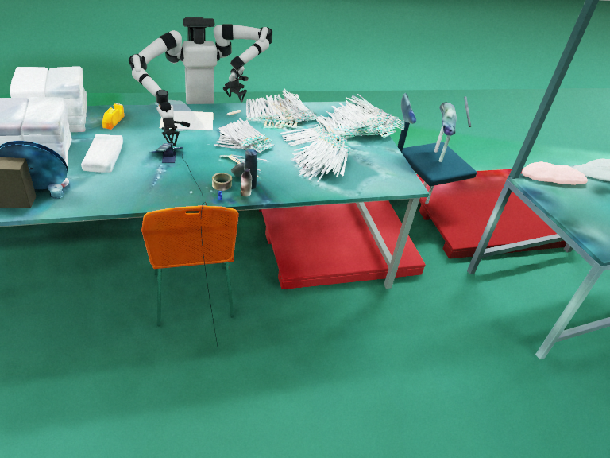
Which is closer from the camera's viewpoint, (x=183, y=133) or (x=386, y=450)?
(x=386, y=450)

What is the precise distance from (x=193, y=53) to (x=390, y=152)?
1289 millimetres

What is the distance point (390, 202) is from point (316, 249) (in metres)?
0.934

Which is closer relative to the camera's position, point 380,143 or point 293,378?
point 293,378

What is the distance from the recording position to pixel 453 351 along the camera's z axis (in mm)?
3053

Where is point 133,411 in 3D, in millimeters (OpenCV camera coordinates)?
(-830, 880, 2561)

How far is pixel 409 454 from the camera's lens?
2.552m

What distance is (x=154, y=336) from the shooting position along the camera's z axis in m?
2.903

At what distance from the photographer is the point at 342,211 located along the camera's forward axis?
12.375 ft

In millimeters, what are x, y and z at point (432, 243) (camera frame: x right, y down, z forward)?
(905, 104, 3765)

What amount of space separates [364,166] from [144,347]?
1.559 meters

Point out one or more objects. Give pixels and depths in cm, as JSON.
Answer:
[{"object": "orange chair", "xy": [160, 228], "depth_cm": 244.6}]

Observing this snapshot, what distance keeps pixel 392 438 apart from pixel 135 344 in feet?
4.670

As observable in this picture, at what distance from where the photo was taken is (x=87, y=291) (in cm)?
309.0

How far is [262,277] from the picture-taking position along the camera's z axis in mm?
3333

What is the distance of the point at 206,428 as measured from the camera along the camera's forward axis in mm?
2535

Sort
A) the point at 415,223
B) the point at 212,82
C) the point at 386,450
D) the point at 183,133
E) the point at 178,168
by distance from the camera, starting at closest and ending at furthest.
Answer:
the point at 386,450 < the point at 178,168 < the point at 183,133 < the point at 212,82 < the point at 415,223

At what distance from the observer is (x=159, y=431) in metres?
2.501
